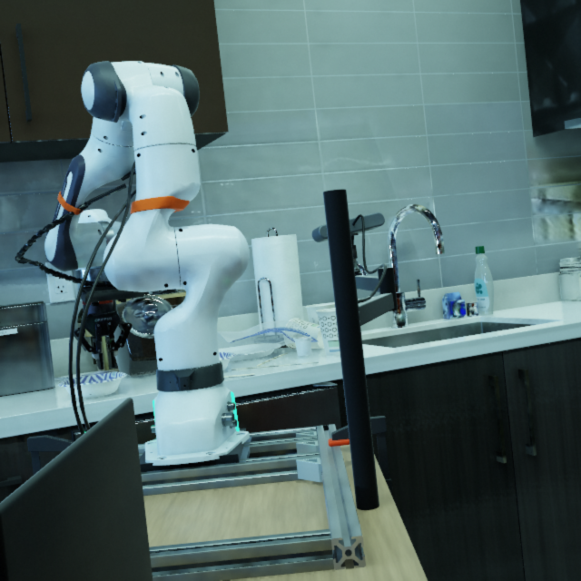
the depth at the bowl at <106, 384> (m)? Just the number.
1.8
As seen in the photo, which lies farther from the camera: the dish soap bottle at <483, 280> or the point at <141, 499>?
dish soap bottle at <483, 280>
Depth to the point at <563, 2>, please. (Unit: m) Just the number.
2.7
